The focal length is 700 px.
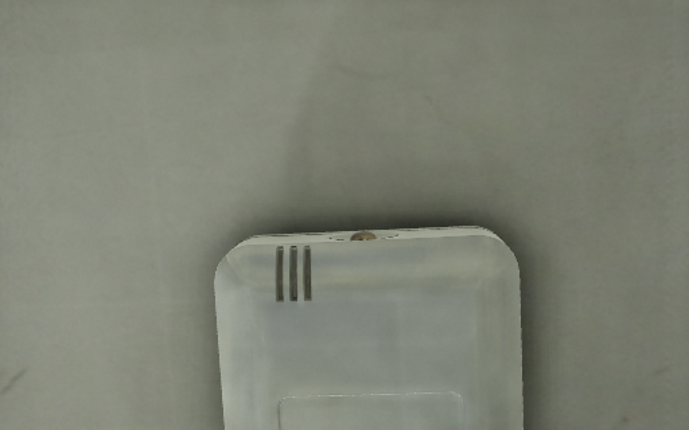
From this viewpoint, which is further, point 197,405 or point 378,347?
point 197,405

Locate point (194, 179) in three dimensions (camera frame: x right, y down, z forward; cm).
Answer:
(-3.0, -0.7, 13.8)

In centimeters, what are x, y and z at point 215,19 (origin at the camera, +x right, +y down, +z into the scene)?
(-2.4, -3.7, 13.3)

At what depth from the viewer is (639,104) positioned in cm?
13.1

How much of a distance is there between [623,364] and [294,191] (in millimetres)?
73

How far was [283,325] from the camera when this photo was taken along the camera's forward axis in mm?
120

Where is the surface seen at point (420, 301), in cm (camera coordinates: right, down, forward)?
(1.3, 1.5, 11.8)

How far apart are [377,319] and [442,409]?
0.76 inches

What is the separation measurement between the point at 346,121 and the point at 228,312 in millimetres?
42

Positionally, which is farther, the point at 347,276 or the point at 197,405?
the point at 197,405

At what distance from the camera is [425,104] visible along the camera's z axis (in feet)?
0.437

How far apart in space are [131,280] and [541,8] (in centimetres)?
9.6

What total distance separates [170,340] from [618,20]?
107mm

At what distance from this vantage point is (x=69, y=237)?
0.141 m

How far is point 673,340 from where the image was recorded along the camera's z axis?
137 mm

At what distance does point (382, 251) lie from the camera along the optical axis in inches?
4.74

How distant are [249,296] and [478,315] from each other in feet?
0.129

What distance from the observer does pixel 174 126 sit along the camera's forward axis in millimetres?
137

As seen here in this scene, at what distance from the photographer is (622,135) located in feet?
0.432

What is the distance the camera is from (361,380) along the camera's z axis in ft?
0.394
